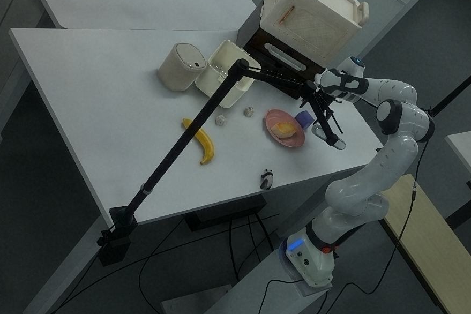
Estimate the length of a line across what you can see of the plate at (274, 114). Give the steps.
Physical size ≈ 19.6 cm
Opposite edges: (267, 111), (301, 145)
Size in pixels = √((301 − 267)² + (145 − 111)²) = 48 px
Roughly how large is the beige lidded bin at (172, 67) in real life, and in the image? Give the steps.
Physical size ≈ 18.7 cm
Opposite edges: (163, 84), (197, 48)
Size in pixels = √((197 − 163)² + (84 − 48)²) = 50 px
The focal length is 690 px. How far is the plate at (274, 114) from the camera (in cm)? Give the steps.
Distance = focal length × physical size ÷ size in pixels = 690 × 19.6 ÷ 48 = 281.8 cm
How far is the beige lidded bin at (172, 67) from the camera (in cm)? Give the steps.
Distance = focal length × physical size ÷ size in pixels = 690 × 18.7 ÷ 50 = 258.1 cm
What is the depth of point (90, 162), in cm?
212.3
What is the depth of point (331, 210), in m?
2.456
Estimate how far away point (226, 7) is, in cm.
323.3
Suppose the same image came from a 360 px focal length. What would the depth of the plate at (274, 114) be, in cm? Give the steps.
Distance = focal length × physical size ÷ size in pixels = 360 × 19.6 ÷ 48 = 147.0 cm
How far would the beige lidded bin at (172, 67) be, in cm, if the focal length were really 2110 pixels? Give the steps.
Distance = focal length × physical size ÷ size in pixels = 2110 × 18.7 ÷ 50 = 789.1 cm
